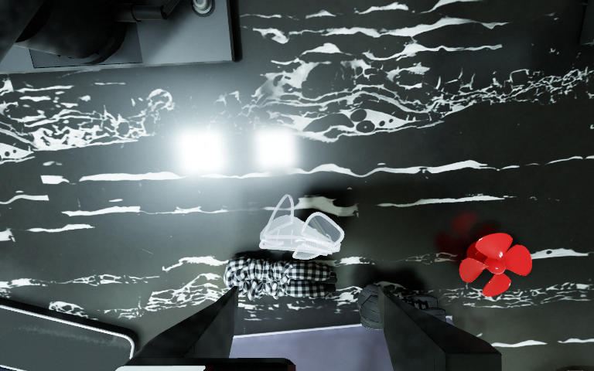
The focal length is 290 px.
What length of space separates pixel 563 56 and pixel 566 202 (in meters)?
0.119

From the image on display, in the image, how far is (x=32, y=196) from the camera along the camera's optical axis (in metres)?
0.255

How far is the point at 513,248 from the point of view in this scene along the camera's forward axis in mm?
239

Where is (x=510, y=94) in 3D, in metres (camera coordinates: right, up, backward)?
(0.165, 0.070, -0.227)

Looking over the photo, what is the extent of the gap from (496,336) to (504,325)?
1.4cm

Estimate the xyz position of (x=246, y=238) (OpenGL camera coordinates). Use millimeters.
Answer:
(-45, -47, -263)

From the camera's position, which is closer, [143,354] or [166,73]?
[143,354]

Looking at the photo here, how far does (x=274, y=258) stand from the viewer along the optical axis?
26.8cm

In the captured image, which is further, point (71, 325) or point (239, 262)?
point (71, 325)

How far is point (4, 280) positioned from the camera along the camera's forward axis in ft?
0.911

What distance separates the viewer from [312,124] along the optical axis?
235 mm

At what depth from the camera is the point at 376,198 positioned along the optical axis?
251 mm

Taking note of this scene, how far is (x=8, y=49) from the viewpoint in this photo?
12.7cm

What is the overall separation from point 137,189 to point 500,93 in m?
0.304

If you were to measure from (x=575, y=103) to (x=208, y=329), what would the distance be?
301 millimetres

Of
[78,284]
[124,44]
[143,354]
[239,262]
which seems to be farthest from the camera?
[78,284]

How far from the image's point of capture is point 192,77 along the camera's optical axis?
8.94 inches
